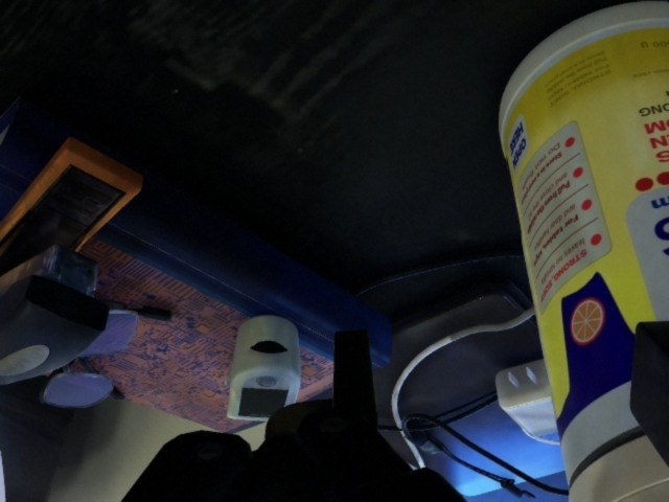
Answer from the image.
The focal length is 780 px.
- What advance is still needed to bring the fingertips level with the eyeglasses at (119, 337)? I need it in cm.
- Around 21.1 cm.
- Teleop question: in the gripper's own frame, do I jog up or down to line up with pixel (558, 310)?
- Down.
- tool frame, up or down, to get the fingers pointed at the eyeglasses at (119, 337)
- Down.
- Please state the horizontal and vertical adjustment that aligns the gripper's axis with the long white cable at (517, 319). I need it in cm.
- Right by 6.6 cm, down by 9.9 cm.
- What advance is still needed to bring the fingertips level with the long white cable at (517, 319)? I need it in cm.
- Around 25.6 cm.
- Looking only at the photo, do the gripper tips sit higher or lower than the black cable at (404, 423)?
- Higher.
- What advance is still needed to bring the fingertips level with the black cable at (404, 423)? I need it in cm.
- Around 33.6 cm.
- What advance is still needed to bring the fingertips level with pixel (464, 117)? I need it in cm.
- Around 21.8 cm.
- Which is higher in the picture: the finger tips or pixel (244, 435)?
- The finger tips.
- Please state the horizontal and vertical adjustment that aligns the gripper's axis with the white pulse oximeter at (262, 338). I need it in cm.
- Left by 7.4 cm, down by 9.1 cm.
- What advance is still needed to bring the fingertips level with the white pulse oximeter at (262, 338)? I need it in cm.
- Around 21.1 cm.
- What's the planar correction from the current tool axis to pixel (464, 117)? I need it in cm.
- Right by 2.4 cm, up by 2.1 cm.
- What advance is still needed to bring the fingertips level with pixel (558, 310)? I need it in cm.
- Around 9.7 cm.
